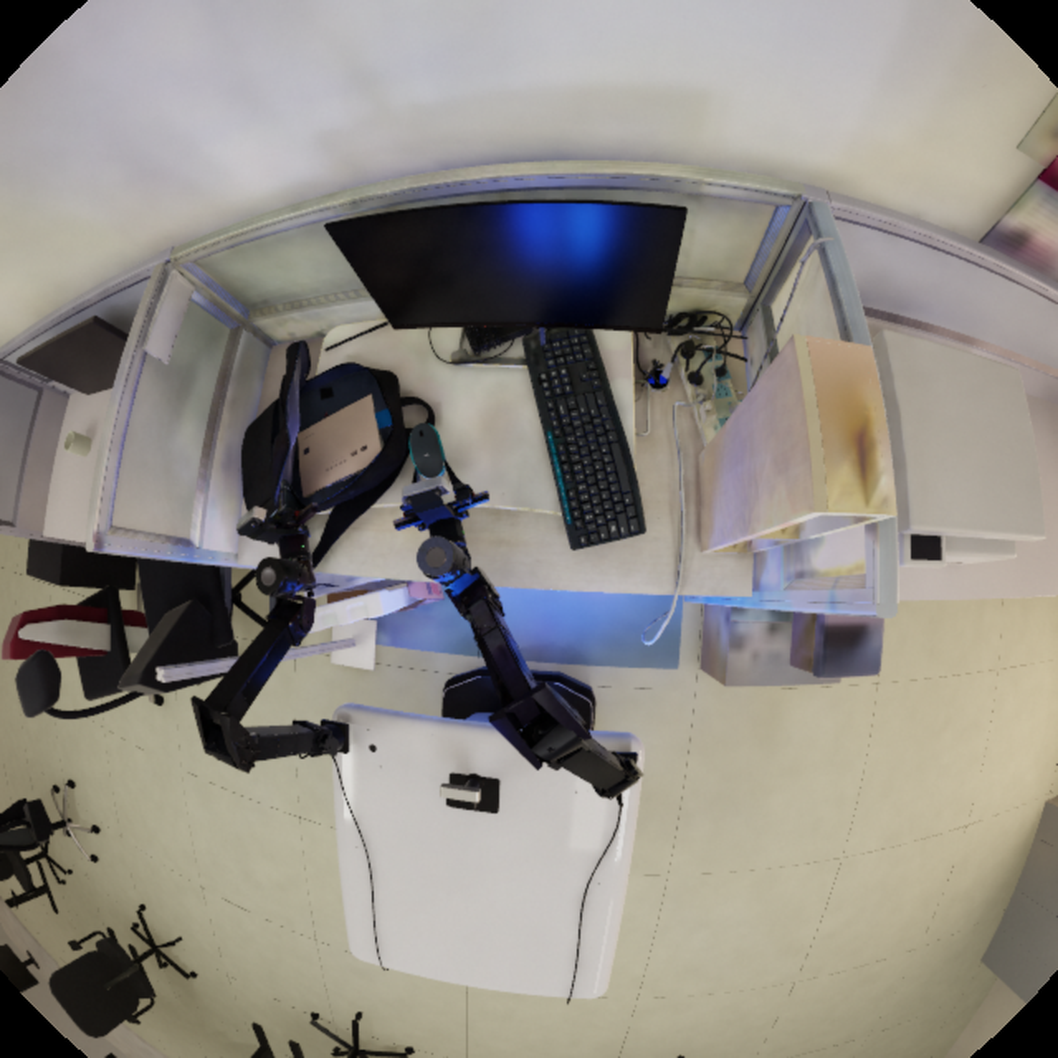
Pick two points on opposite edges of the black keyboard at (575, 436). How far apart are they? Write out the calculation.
Physical span ≈ 15.3 cm
Opposite edges: (545, 444), (622, 426)
Span in the image = √((622 - 545)² + (444 - 426)²) = 79 px
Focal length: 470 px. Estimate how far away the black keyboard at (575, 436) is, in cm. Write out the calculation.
Distance = focal length × physical span / span in the image = 470 × 15.3 / 79 = 91.0 cm
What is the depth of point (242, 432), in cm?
104.7
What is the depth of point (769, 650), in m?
1.250
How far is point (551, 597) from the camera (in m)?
1.686
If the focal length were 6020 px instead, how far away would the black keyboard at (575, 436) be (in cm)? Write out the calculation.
Distance = focal length × physical span / span in the image = 6020 × 15.3 / 79 = 1165.9 cm
